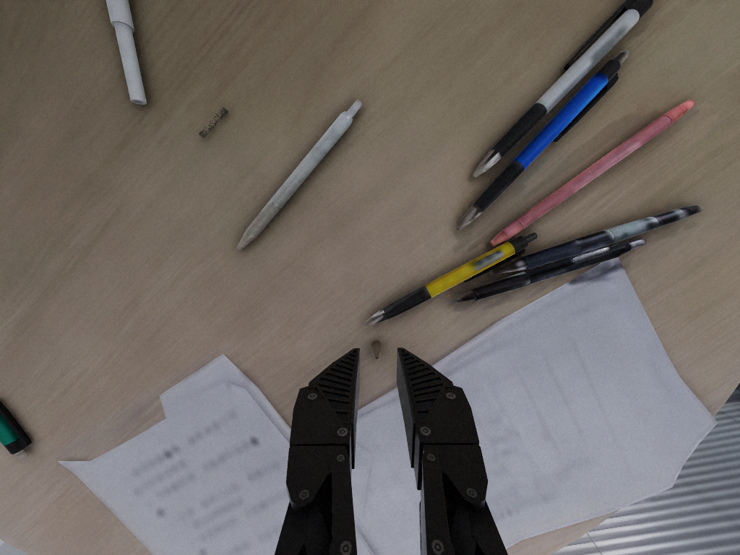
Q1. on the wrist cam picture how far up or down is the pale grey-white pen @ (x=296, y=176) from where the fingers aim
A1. 12.8 cm up

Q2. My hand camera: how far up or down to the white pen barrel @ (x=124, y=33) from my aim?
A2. 21.2 cm up

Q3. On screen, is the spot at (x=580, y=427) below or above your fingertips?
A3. Below

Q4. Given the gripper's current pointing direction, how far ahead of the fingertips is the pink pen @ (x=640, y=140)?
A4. 3.2 cm

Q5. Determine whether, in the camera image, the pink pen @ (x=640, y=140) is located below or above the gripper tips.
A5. Above

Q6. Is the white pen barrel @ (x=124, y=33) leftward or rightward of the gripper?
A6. Left

